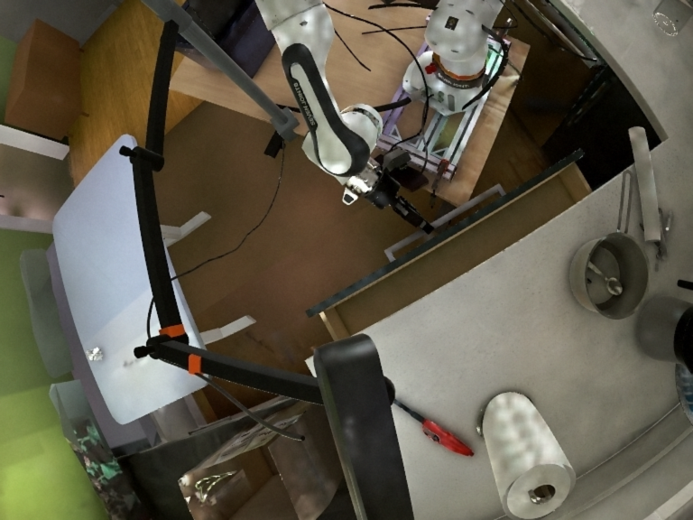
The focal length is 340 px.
Of the kitchen paper roll at (541, 456) and the red long lighter at (449, 441), is the latter farther from the camera? True or false? -> true
Which is closer: point (346, 241), the jug at (653, 321)? -> the jug at (653, 321)
Calculate the distance from the kitchen paper roll at (541, 456) to the jug at (653, 321). Report lengths in cm. -> 42.7 cm
So how far away from us is the metal pot at (631, 257) in this picture? Report lengths in cm. -> 54.7 cm
What is the depth value of the metal utensils at (662, 253)? Report lengths in cm. -> 55.1 cm
Range to point (128, 345)? Report lengths in cm. -> 113.0 cm
Which is farther from the spot the photo was taken from, point (503, 219) or point (429, 330)? -> point (503, 219)
